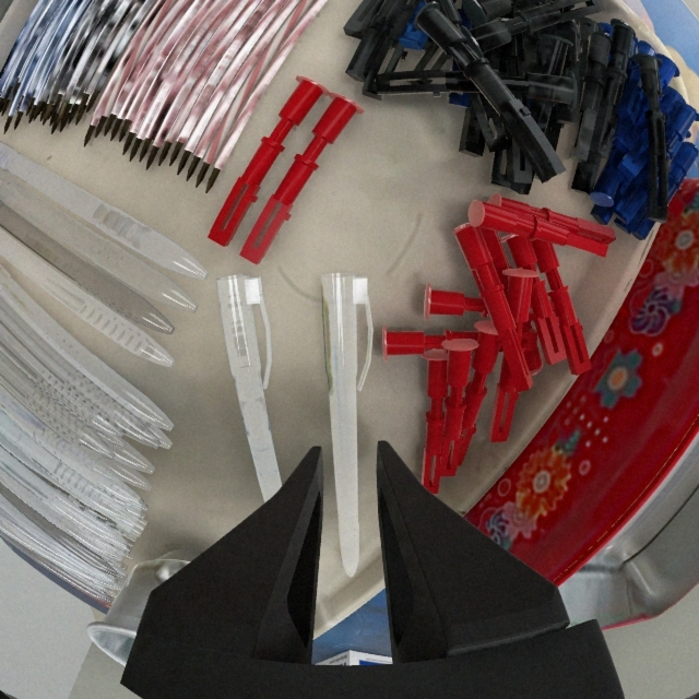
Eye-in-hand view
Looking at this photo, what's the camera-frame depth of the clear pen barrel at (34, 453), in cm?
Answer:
9.8 cm
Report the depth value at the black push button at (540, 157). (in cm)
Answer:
6.1 cm
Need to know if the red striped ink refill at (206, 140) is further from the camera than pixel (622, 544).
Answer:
no
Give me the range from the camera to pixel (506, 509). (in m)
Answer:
0.112 m
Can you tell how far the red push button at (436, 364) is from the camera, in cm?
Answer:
10.2 cm
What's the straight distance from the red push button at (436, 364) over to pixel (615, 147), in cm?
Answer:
9.3 cm
